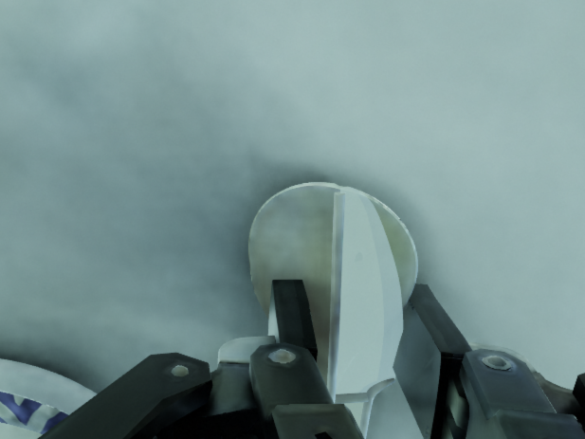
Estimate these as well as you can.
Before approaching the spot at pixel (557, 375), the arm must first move 2.4 inches to the right and 0.9 inches down.
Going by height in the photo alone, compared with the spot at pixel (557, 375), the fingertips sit higher.
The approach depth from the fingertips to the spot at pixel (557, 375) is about 0.5 inches.
